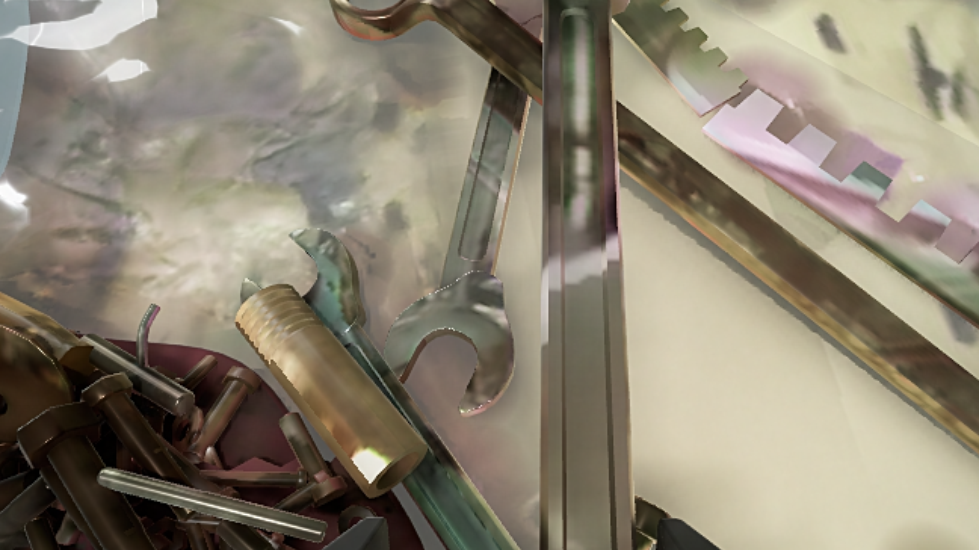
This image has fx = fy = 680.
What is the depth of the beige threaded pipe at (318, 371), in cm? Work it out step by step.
Physical size ≈ 5.6 cm
Edges: (255, 293), (403, 478)
Apparent size = √((403 - 255)² + (478 - 293)²) = 237 px
Distance = focal length · physical size / apparent size = 680 · 5.6 / 237 = 16.1 cm
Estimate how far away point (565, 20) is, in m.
0.117
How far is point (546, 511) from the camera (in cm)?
8.4
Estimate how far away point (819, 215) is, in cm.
19.6
